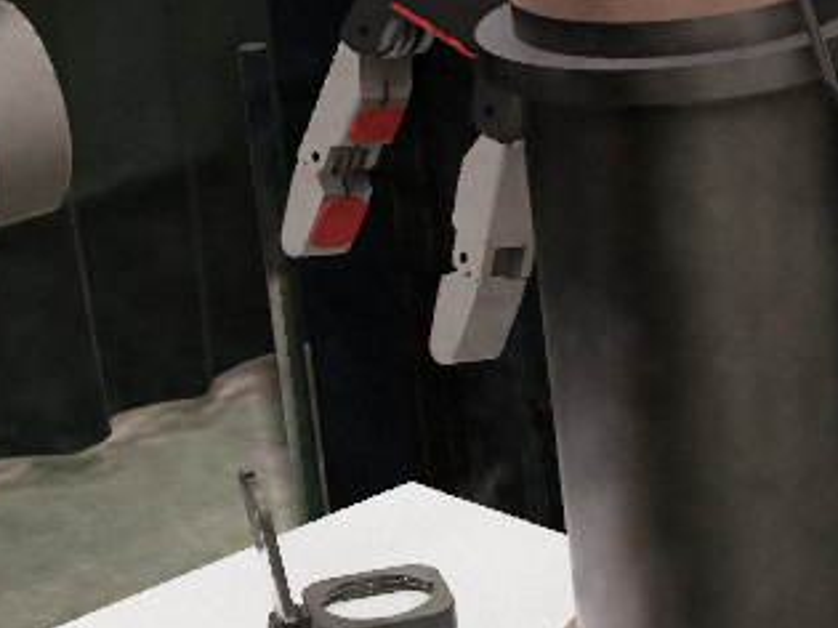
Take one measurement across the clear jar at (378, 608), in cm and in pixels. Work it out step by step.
True size ≈ 9.5 cm
Edge pixels: (269, 619), (454, 601)
Size in pixels = sqrt((454 - 269)^2 + (619 - 601)^2) = 186 px
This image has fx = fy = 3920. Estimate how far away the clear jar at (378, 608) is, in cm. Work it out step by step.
Distance = focal length * true size / size in pixels = 3920 * 9.5 / 186 = 200.2 cm
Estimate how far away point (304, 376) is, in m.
3.616
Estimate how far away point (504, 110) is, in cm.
194.6
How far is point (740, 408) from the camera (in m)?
1.498
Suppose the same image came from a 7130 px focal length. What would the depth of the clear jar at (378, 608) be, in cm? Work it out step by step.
Distance = focal length * true size / size in pixels = 7130 * 9.5 / 186 = 364.2 cm
